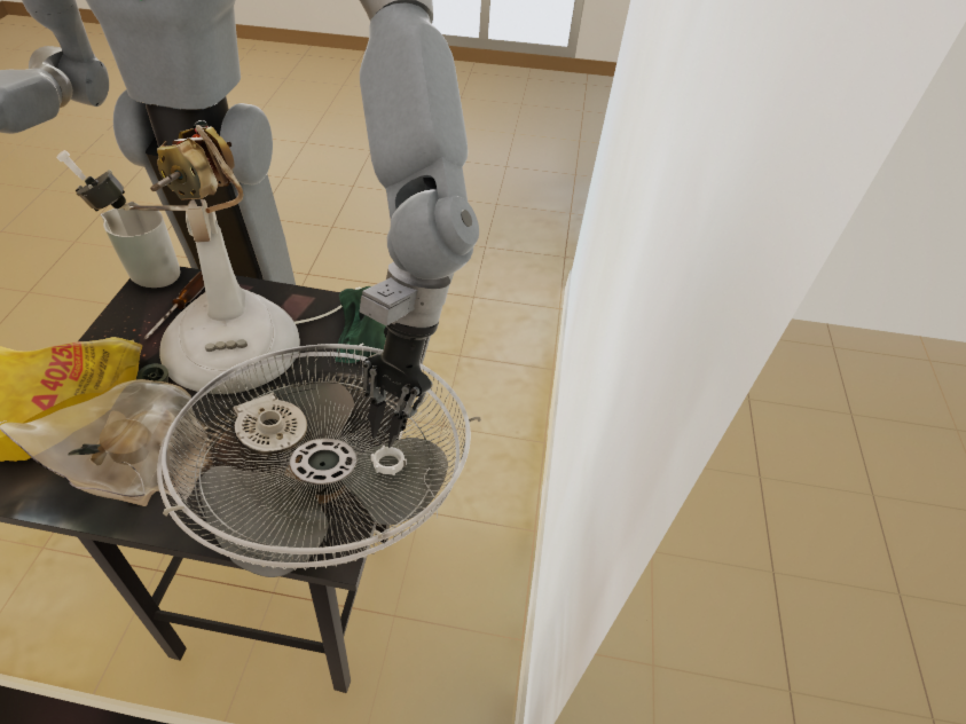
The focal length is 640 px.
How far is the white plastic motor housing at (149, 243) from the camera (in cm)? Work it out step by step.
Real size ≈ 9.5 cm
Opposite edges: (118, 255), (169, 236)
Size in the image = √((169 - 118)² + (255 - 236)²) = 54 px
Depth = focal length · real size / size in the image = 640 · 9.5 / 54 = 112.6 cm
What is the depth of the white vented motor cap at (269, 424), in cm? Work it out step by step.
Real size ≈ 10.6 cm
Opposite edges: (236, 438), (303, 412)
Size in the image = √((303 - 236)² + (438 - 412)²) = 72 px
Depth = focal length · real size / size in the image = 640 · 10.6 / 72 = 94.2 cm
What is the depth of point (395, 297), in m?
0.707
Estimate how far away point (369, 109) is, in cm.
72.4
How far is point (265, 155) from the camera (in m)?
1.280
